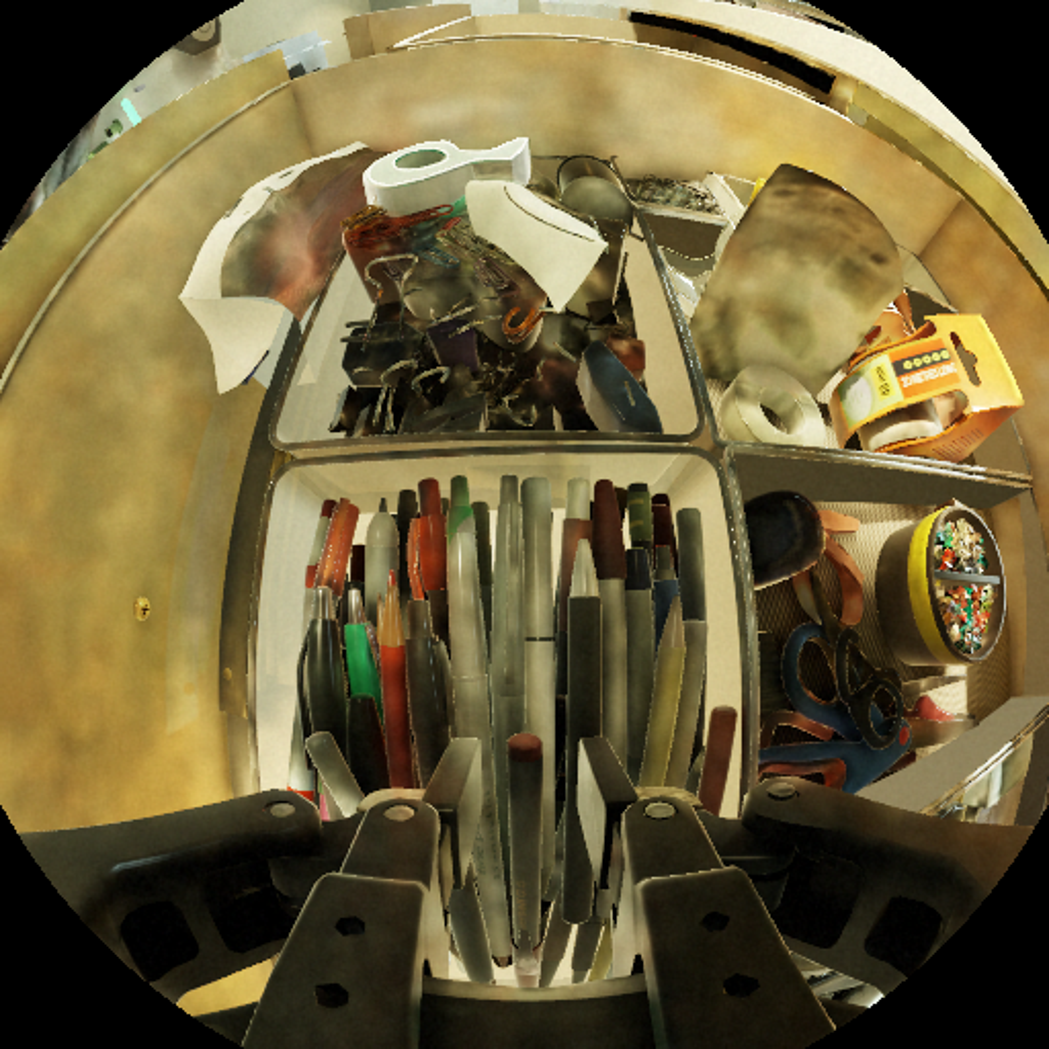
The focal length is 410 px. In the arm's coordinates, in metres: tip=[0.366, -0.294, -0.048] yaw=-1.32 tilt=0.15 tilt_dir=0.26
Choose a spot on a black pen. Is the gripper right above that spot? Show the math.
Black pen: pixel (580, 662)
Spot straight below the gripper: (528, 758)
Error right in the picture: about 0.014 m
Error up in the picture: about 0.028 m
Picture right, in the arm's axes = (cos(yaw), sin(yaw)) = (cos(-1.32), sin(-1.32)) = (0.248, -0.969)
Picture up, in the arm's axes = (-sin(yaw), cos(yaw)) = (0.969, 0.248)
Move = error right * picture right + error up * picture up = 0.014 * (0.248, -0.969) + 0.028 * (0.969, 0.248) = (0.031, -0.007) m
Goal = tip + move = (0.366, -0.294) + (0.031, -0.007) = (0.397, -0.301) m
Length of the move = sqrt(0.031^2 + (-0.007)^2) = 0.032 m
Lined up (within 0.02 m)? 0.032 >= 0.02, so no
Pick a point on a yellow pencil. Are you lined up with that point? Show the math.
Yellow pencil: pixel (658, 750)
Spot straight below the gripper: (528, 758)
Error right in the picture: about 0.038 m
Error up in the picture: about 0.001 m
Picture right, in the arm's axes = (cos(yaw), sin(yaw)) = (cos(-1.32), sin(-1.32)) = (0.248, -0.969)
Picture up, in the arm's axes = (-sin(yaw), cos(yaw)) = (0.969, 0.248)
Move = error right * picture right + error up * picture up = 0.038 * (0.248, -0.969) + 0.001 * (0.969, 0.248) = (0.010, -0.037) m
Goal = tip + move = (0.366, -0.294) + (0.010, -0.037) = (0.376, -0.331) m
Length of the move = sqrt(0.010^2 + (-0.037)^2) = 0.038 m
Lined up (within 0.02 m)? 0.038 >= 0.02, so no
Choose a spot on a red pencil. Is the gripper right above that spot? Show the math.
Red pencil: pixel (388, 644)
Spot straight below the gripper: (528, 758)
Error right in the picture: about -0.039 m
Error up in the picture: about 0.033 m
Picture right, in the arm's axes = (cos(yaw), sin(yaw)) = (cos(-1.32), sin(-1.32)) = (0.248, -0.969)
Picture up, in the arm's axes = (-sin(yaw), cos(yaw)) = (0.969, 0.248)
Move = error right * picture right + error up * picture up = -0.039 * (0.248, -0.969) + 0.033 * (0.969, 0.248) = (0.022, 0.046) m
Goal = tip + move = (0.366, -0.294) + (0.022, 0.046) = (0.388, -0.248) m
Length of the move = sqrt(0.022^2 + 0.046^2) = 0.051 m
Lined up (within 0.02 m)? 0.051 >= 0.02, so no
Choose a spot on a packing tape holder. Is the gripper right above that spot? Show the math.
Packing tape holder: pixel (892, 380)
Spot straight below the gripper: (528, 758)
Error right in the picture: about 0.173 m
Error up in the picture: about 0.136 m
Picture right, in the arm's axes = (cos(yaw), sin(yaw)) = (cos(-1.32), sin(-1.32)) = (0.248, -0.969)
Picture up, in the arm's axes = (-sin(yaw), cos(yaw)) = (0.969, 0.248)
Move = error right * picture right + error up * picture up = 0.173 * (0.248, -0.969) + 0.136 * (0.969, 0.248) = (0.175, -0.134) m
Goal = tip + move = (0.366, -0.294) + (0.175, -0.134) = (0.541, -0.428) m
Length of the move = sqrt(0.175^2 + (-0.134)^2) = 0.220 m
Lined up (within 0.02 m)? 0.220 >= 0.02, so no
